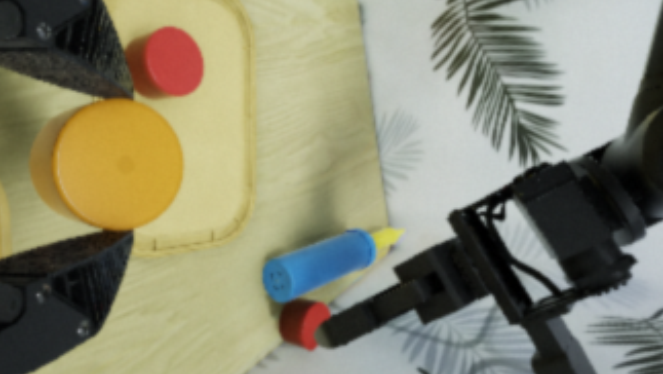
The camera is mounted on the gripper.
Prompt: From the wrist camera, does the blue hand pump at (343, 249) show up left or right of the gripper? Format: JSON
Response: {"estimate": "right"}

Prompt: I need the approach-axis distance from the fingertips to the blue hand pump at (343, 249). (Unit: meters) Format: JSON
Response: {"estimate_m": 0.346}

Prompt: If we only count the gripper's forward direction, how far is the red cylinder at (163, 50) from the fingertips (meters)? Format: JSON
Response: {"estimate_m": 0.147}

